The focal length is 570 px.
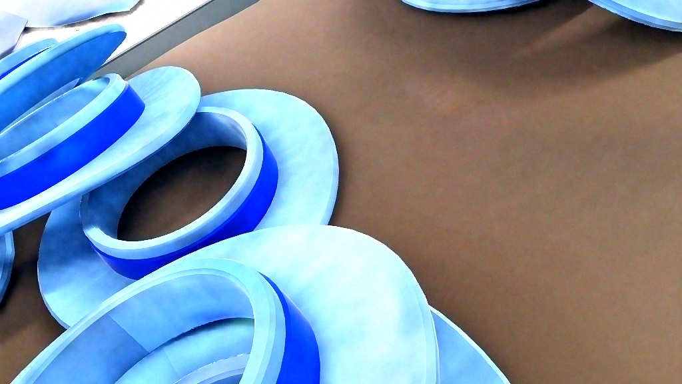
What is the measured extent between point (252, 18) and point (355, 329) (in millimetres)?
256

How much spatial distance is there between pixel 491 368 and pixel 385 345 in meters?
0.034

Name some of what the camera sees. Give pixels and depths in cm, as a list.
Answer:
- piled blue ring (40, 177): 22.4 cm

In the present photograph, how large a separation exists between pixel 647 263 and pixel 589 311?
2.4cm

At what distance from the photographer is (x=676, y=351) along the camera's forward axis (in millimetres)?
156

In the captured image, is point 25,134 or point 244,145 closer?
point 244,145

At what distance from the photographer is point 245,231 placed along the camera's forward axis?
216 mm

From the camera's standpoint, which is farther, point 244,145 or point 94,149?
point 244,145

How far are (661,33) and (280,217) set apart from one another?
0.174 metres

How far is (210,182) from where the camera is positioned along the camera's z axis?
0.252m

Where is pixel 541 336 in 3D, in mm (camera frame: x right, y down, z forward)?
(59, 43, 168)

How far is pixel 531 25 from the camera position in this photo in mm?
262

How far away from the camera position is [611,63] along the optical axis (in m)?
0.232

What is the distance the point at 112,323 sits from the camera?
6.06 inches

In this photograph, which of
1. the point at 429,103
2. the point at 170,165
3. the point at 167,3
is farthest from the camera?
the point at 167,3

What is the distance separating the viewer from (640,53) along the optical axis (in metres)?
0.232

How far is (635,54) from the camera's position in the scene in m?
0.232

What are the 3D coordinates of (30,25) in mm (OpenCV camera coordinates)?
(-227, -122, 417)
